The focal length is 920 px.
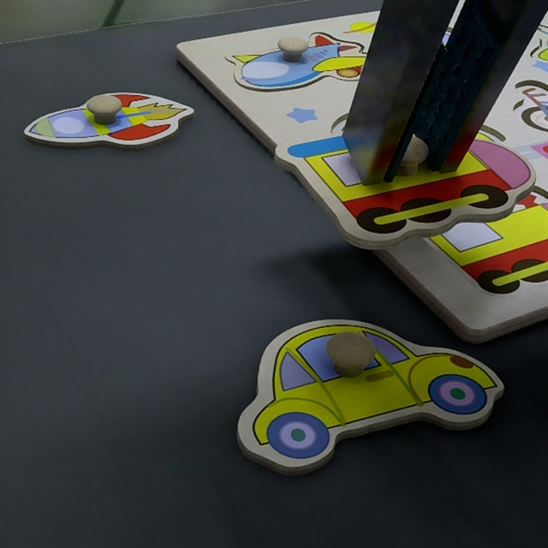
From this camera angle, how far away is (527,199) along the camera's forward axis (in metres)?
0.34

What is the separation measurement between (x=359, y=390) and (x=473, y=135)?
7.8cm

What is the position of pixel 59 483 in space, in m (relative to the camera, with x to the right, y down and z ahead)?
(-0.052, 0.051, 0.224)

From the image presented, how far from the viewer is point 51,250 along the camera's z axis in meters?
0.30

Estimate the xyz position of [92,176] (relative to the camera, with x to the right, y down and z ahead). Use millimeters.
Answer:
(-67, -36, 340)

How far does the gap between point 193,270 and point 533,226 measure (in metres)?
0.12

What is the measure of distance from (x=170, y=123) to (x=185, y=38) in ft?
0.32

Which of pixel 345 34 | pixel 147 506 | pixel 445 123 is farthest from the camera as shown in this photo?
pixel 345 34

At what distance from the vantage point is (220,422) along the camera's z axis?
24.3 cm

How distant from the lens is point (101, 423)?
0.789 ft

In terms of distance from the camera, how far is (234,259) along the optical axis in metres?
0.30

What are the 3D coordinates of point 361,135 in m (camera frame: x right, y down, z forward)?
(0.025, -0.039, 0.258)

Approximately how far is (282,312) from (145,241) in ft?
0.19

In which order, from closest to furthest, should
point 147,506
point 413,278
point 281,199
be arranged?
point 147,506 < point 413,278 < point 281,199

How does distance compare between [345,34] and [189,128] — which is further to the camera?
[345,34]

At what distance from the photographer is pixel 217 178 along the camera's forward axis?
0.34 m

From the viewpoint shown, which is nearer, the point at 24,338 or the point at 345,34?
the point at 24,338

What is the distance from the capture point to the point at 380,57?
0.24 m

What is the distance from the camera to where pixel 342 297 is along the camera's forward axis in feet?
0.95

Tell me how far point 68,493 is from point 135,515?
18 millimetres

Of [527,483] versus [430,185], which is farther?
[430,185]

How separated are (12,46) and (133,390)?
0.24 meters

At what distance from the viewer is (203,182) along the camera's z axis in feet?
1.12
